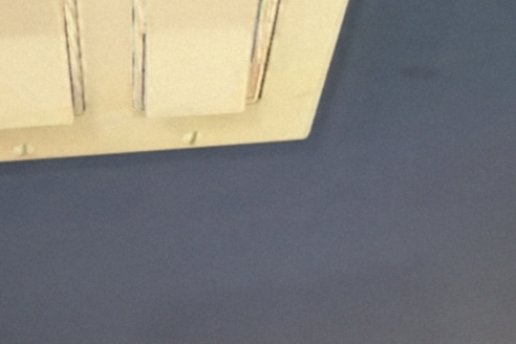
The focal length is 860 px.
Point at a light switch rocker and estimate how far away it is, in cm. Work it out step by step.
Location: (214, 71)
Endpoints: (145, 19), (255, 21)
Apparent size = √((255 - 145)² + (21 - 19)²) = 110 px
True size ≈ 2.5 cm
Distance = focal length · true size / apparent size = 860 · 2.5 / 110 = 19.5 cm
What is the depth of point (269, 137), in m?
0.242
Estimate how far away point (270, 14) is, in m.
0.198
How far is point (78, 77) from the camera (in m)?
0.208
